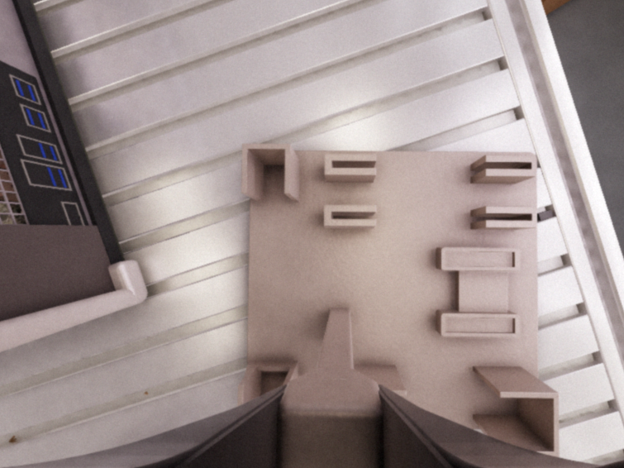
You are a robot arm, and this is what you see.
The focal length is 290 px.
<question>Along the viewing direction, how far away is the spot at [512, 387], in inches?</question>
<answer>That's 6.5 inches.</answer>
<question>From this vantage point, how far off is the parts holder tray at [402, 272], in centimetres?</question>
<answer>I'd estimate 20.9 centimetres.</answer>
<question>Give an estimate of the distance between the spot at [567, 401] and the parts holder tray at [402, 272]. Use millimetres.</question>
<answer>It's about 167 millimetres.</answer>
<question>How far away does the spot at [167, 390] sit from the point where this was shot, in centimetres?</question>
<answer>Looks like 25.7 centimetres.</answer>
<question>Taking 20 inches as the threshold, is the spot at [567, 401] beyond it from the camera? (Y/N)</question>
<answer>N</answer>
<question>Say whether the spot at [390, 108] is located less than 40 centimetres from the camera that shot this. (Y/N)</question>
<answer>Y</answer>
